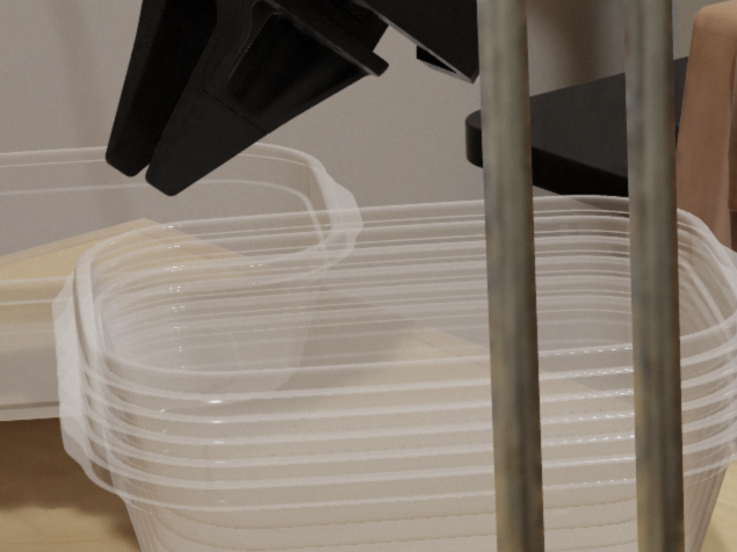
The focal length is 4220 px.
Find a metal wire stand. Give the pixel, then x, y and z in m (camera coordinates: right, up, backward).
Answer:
[506, 259], at (0.026, 0.003, -0.811)

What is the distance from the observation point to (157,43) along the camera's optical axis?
132.6cm

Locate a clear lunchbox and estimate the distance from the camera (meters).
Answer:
[325, 271], 1.335 meters

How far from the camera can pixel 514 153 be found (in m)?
0.80

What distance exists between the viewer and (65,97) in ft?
8.96

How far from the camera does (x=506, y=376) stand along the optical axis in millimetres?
818

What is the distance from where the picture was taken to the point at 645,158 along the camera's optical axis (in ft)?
2.68

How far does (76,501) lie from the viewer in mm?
1354

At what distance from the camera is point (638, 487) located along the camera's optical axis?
2.757 ft
